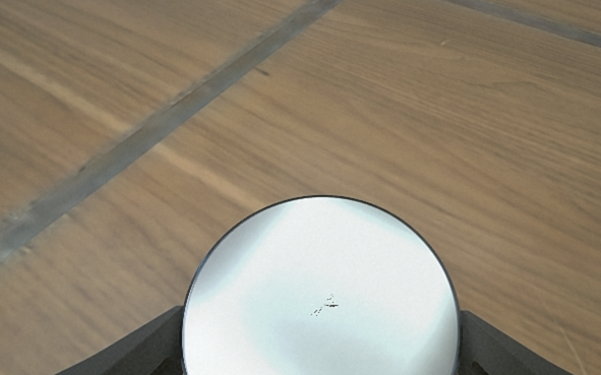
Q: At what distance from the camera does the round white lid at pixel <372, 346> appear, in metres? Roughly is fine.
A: 0.10 metres
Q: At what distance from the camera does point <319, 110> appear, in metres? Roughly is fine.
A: 0.21 metres
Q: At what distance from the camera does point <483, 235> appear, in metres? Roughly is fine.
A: 0.16 metres
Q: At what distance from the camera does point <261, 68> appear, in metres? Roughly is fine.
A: 0.24 metres
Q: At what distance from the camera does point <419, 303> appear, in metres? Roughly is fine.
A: 0.11 metres
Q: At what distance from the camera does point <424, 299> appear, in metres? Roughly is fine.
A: 0.11 metres
